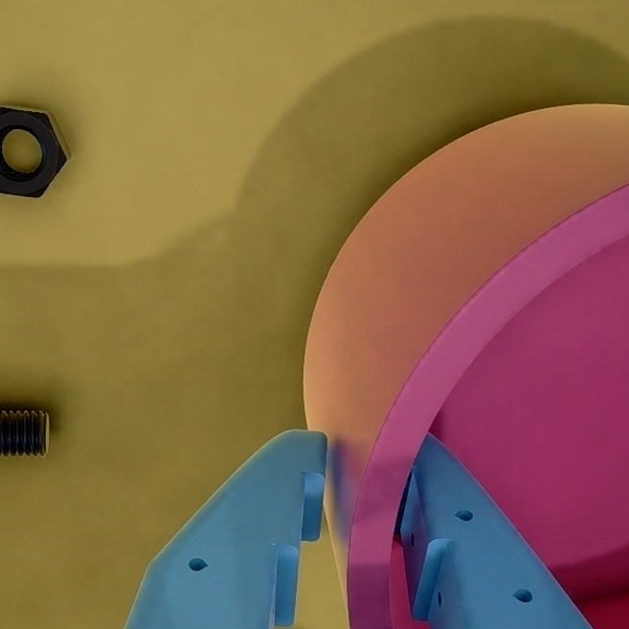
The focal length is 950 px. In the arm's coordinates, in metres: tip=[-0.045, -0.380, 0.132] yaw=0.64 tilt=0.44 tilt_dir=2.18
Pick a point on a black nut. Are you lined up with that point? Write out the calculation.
Black nut: pixel (3, 183)
Where the gripper would land: (234, 303)
Error right in the picture ~ -0.036 m
Error up in the picture ~ 0.022 m
Picture right, in the arm's axes = (cos(yaw), sin(yaw)) = (cos(0.64), sin(0.64)) = (0.802, 0.597)
Picture up, in the arm's axes = (-sin(yaw), cos(yaw)) = (-0.597, 0.802)
Move = error right * picture right + error up * picture up = -0.036 * (0.802, 0.597) + 0.022 * (-0.597, 0.802) = (-0.042, -0.004) m
Goal = tip + move = (-0.045, -0.380) + (-0.042, -0.004) = (-0.087, -0.384) m
Length of the move = sqrt((-0.042)**2 + (-0.004)**2) = 0.042 m
Lined up (within 0.02 m)? 0.042 >= 0.02, so no
